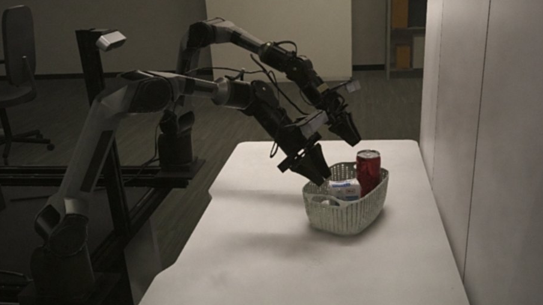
Q1. Please report the distance between the lens and pixel x=199, y=38.
A1. 1.29 metres, roughly.

Q2. Depth comparison between pixel x=289, y=152 and pixel x=34, y=183: which is farther?
A2. My answer is pixel x=34, y=183.

Q3. What's the camera depth reading for the green basket near x=320, y=221?
A3. Looks like 1.16 metres.

Q4. Distance of pixel x=461, y=151 from camera < 0.5 metres? Reply YES or NO.
A4. NO

Q5. How far away does pixel x=307, y=197 sit from the point where this was shot?
A5. I'd say 1.15 metres.

Q6. distance from camera to pixel x=143, y=187?
A6. The camera is 1.51 metres from pixel x=143, y=187.

